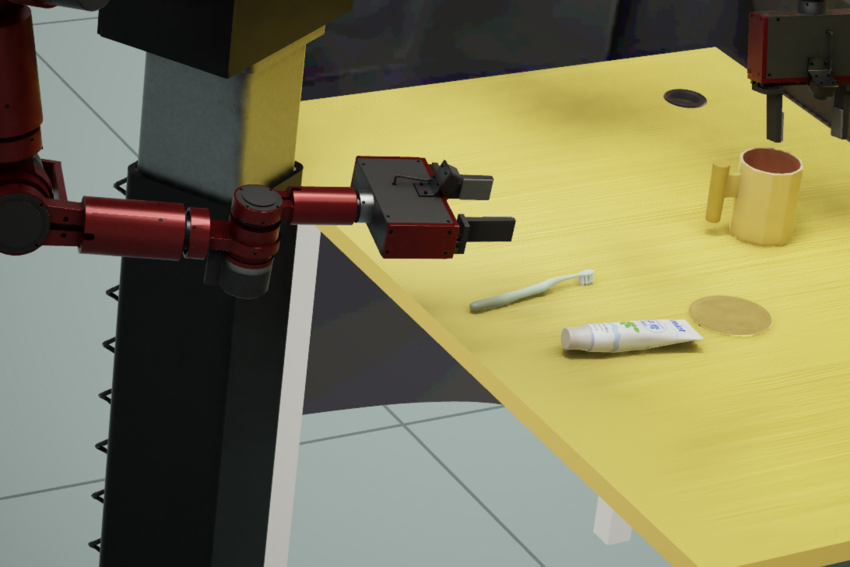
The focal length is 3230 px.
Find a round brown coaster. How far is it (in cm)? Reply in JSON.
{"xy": [717, 308], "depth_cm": 384.9}
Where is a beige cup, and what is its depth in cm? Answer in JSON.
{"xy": [773, 184], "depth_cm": 398.2}
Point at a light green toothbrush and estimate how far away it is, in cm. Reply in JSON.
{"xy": [499, 299], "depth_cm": 378.8}
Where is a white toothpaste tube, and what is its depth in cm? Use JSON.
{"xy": [643, 339], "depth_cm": 371.9}
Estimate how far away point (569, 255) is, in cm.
393.8
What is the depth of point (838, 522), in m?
3.438
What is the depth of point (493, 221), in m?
3.633
